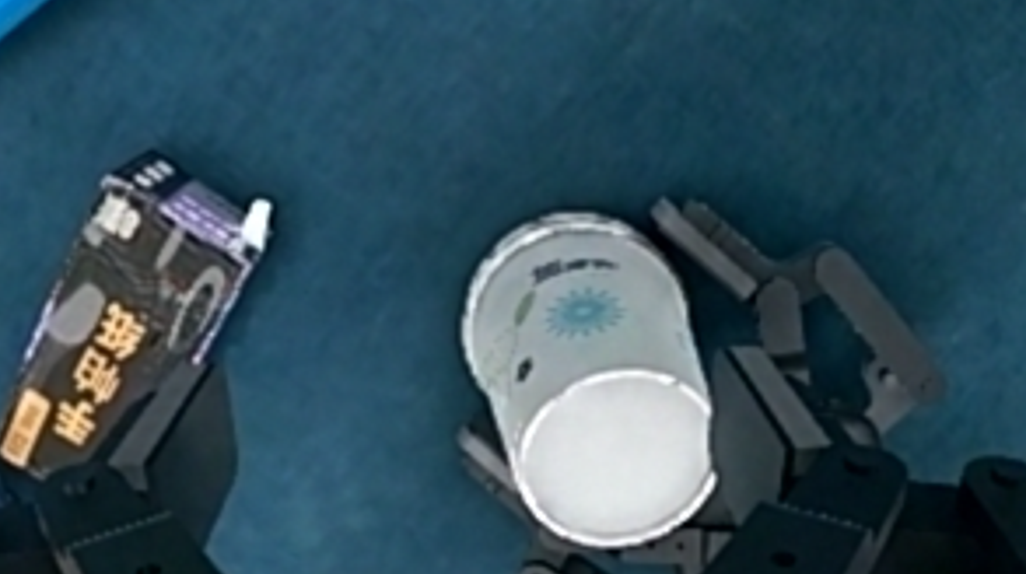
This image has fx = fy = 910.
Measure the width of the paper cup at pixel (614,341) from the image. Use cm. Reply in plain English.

In reality, the paper cup at pixel (614,341) is 4.6 centimetres wide.

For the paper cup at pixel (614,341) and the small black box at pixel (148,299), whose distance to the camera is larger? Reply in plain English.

In this photo, of the paper cup at pixel (614,341) and the small black box at pixel (148,299), the more distant one is the small black box.

